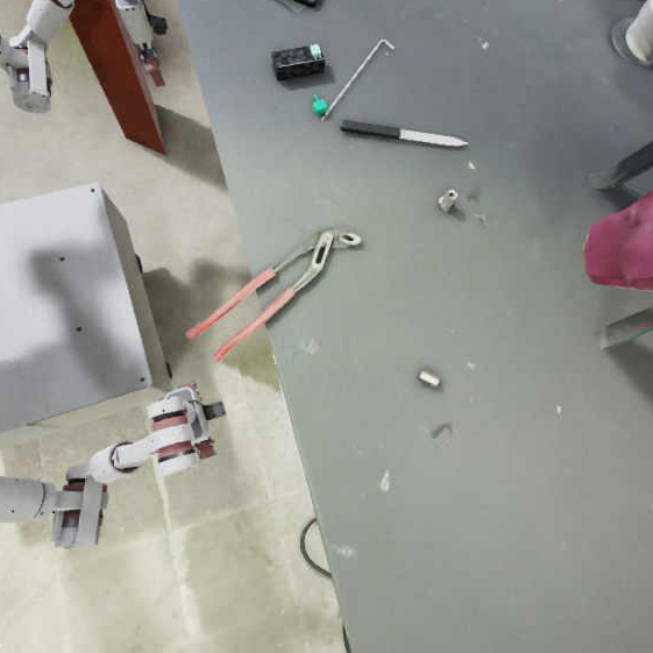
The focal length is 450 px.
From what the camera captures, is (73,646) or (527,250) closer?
(527,250)

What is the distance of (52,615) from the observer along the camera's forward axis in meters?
1.293

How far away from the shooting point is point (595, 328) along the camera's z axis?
63.6 centimetres

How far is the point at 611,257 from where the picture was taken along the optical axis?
1.535 feet

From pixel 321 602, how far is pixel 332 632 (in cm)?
8.8

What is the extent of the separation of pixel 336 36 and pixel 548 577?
837 mm

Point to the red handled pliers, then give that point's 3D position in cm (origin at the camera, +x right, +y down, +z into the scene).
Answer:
[332, 238], at (0.9, -12.2, 63.1)

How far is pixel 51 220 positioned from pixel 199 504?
888 mm

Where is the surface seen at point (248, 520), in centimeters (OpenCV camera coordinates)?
(-23.7, 59.7, 139.0)

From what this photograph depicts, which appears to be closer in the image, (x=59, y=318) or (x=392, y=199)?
(x=392, y=199)

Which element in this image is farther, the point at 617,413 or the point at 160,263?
the point at 160,263

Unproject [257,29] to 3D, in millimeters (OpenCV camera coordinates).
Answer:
(-105, -461, 723)

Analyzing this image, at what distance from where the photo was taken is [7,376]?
3.512 ft

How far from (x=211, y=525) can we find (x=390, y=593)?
993 millimetres

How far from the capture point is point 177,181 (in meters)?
1.667

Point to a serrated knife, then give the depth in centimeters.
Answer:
(395,130), 68.1 centimeters

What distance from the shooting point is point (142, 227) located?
1.611 metres

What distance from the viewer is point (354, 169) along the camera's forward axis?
67.2 cm

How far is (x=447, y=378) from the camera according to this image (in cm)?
60.1

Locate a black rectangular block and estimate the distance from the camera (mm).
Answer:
[293, 58], 681 mm
